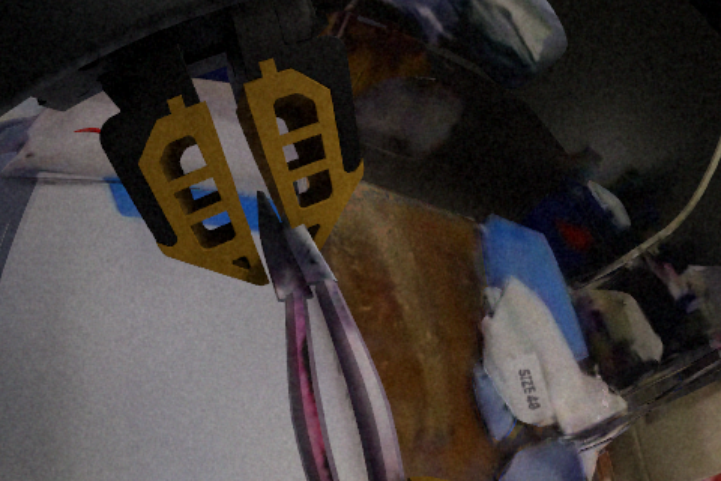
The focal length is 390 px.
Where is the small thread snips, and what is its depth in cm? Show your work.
Location: (292, 275)
Edge pixels: (288, 386), (375, 365)
Apparent size = sqrt((375 - 288)^2 + (386 - 365)^2) = 89 px
True size ≈ 2.2 cm
Depth = focal length * true size / apparent size = 390 * 2.2 / 89 = 9.6 cm
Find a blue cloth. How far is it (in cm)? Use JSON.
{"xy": [541, 271], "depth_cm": 65.0}
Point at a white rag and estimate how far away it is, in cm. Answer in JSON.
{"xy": [527, 334], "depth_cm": 52.5}
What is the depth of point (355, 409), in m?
0.089
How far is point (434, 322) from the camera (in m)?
0.486
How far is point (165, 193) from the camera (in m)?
0.087
